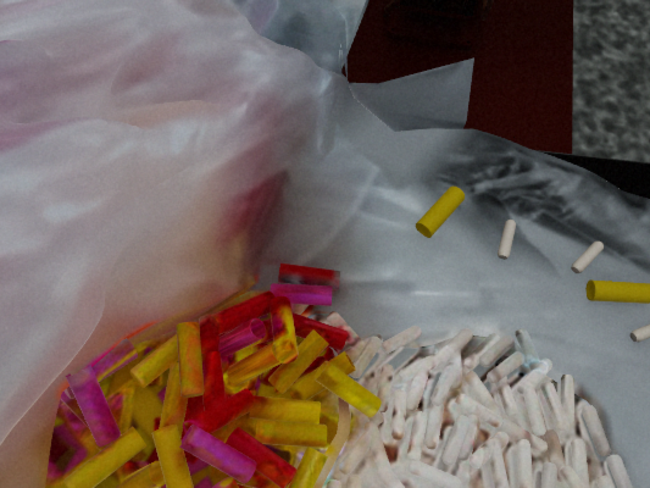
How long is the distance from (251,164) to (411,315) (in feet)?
0.515

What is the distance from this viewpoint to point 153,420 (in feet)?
1.193

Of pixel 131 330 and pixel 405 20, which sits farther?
pixel 405 20

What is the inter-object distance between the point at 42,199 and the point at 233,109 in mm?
141

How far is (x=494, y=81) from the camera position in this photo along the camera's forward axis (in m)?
1.124

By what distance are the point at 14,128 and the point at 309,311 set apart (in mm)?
225

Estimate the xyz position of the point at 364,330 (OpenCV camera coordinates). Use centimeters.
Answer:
(2.8, 6.2, 42.3)

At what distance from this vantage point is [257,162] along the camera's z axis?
16.04 inches

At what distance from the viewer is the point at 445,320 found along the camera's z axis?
429 mm

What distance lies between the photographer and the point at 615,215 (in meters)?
0.461

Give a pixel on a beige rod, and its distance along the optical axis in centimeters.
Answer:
(499, 350), 40.8 centimeters

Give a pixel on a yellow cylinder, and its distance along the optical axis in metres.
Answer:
(172, 406), 0.355 metres

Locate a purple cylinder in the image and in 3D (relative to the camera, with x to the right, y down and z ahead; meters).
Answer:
(195, 447), at (-0.073, 0.115, 0.333)

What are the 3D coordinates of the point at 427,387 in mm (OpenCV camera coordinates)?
(71, 99, 407)

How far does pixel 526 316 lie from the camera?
43.2cm

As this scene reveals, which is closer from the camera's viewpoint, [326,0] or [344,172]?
[344,172]

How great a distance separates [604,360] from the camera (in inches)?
16.59

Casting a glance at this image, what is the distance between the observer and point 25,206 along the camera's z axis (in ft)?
0.828

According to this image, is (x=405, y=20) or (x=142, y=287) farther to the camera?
(x=405, y=20)

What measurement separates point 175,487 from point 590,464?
267mm
